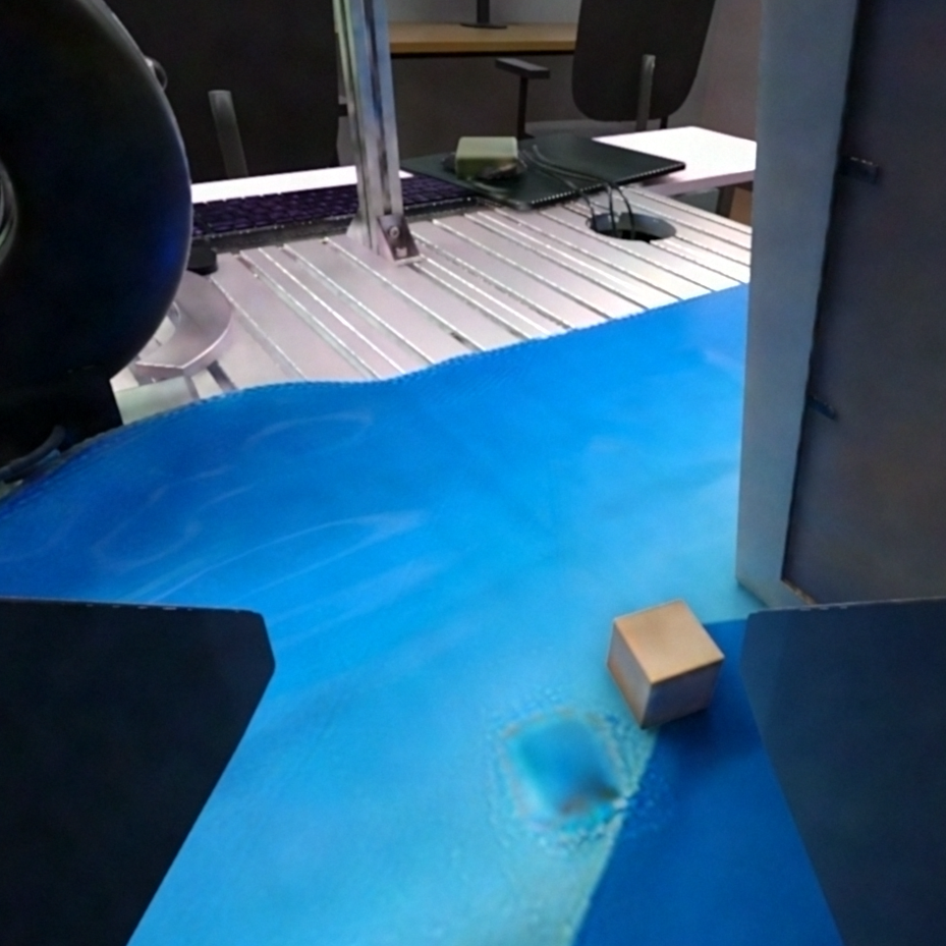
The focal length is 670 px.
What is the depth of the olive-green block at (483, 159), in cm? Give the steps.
Real span ≈ 9.6 cm
Edges: (444, 159), (521, 159)
Span in pixels = 521 − 444 = 77 px
Distance = focal length × real span / span in pixels = 670 × 9.6 / 77 = 83.5 cm
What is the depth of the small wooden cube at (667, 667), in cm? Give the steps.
Real span ≈ 4.1 cm
Edges: (645, 609), (685, 714)
Span in pixels = √((685 − 645)² + (714 − 609)²) = 112 px
Distance = focal length × real span / span in pixels = 670 × 4.1 / 112 = 24.5 cm
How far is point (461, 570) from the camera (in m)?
0.304
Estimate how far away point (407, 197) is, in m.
0.755
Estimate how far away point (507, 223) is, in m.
0.719
